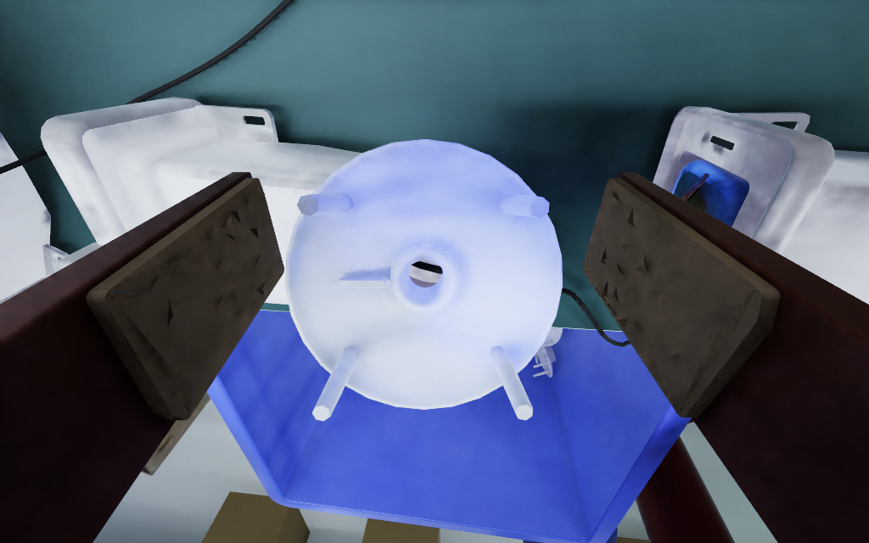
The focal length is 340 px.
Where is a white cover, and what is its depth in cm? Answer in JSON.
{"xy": [343, 309], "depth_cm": 11.4}
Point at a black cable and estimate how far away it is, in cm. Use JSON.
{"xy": [288, 2], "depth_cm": 13.0}
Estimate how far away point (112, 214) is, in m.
0.12
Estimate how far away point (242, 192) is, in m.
0.06
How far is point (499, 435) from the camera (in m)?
0.61
